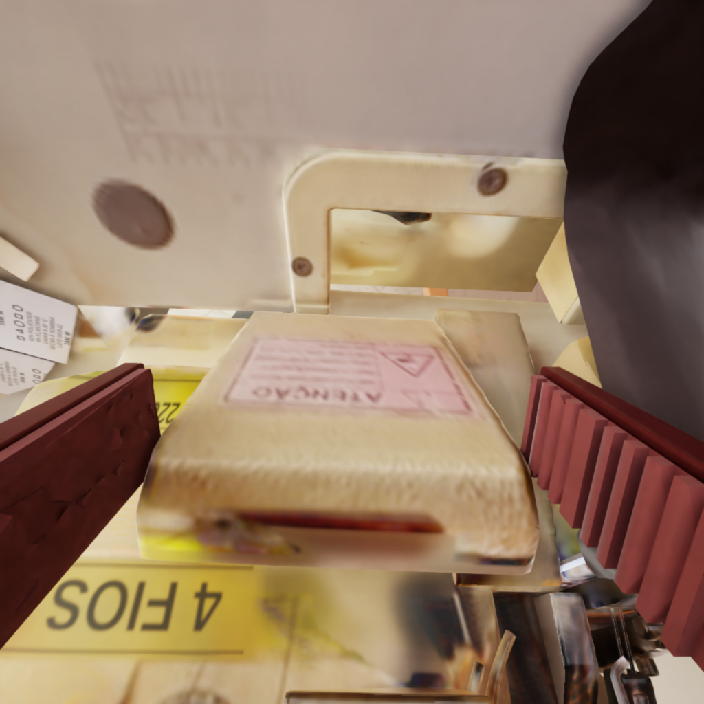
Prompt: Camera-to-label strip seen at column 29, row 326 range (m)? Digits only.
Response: 0.171

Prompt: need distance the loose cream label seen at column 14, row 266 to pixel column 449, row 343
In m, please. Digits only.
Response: 0.172

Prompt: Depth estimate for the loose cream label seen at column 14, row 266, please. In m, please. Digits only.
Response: 0.147

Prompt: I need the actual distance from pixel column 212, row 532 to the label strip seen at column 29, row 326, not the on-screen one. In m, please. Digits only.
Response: 0.167

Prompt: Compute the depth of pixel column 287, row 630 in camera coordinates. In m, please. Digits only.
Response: 0.108

